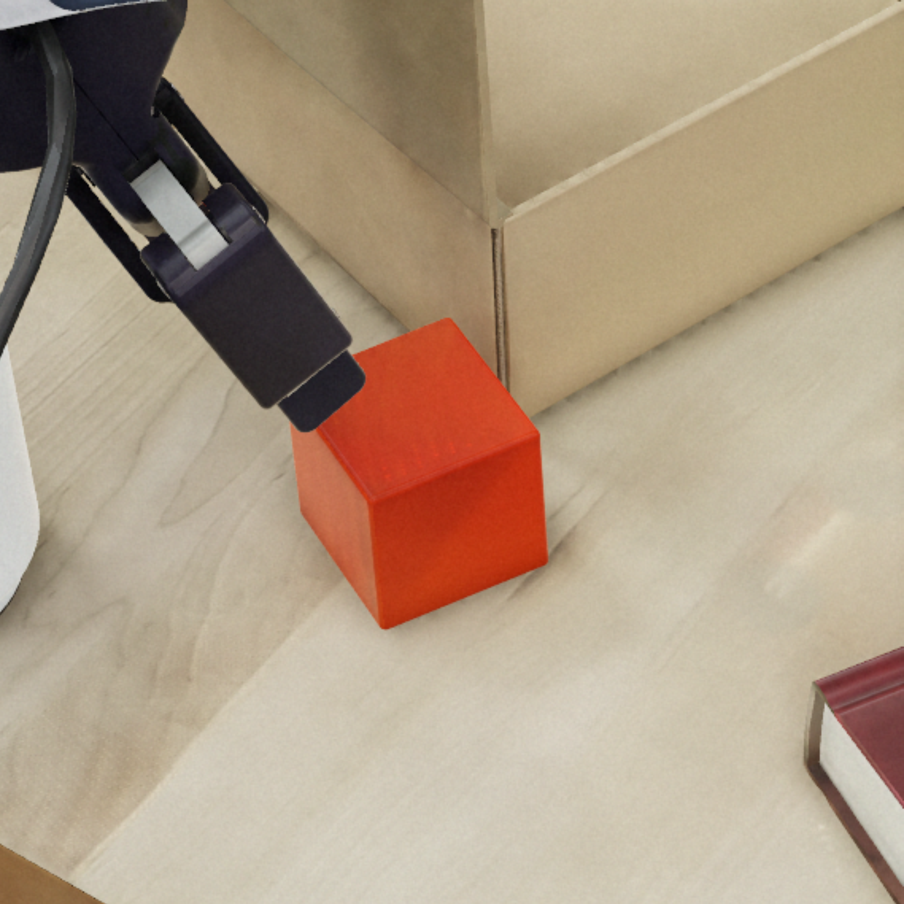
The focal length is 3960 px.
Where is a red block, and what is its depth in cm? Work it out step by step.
Pixel: (405, 453)
Opposite edges: (369, 348), (470, 595)
Apparent span = sqrt((470 - 369)**2 + (595 - 348)**2) = 267 px
True span ~ 7.2 cm
Distance = focal length * true span / apparent span = 3960 * 7.2 / 267 = 106.8 cm
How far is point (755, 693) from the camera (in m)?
1.03
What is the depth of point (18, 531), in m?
1.06
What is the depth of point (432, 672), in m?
1.05
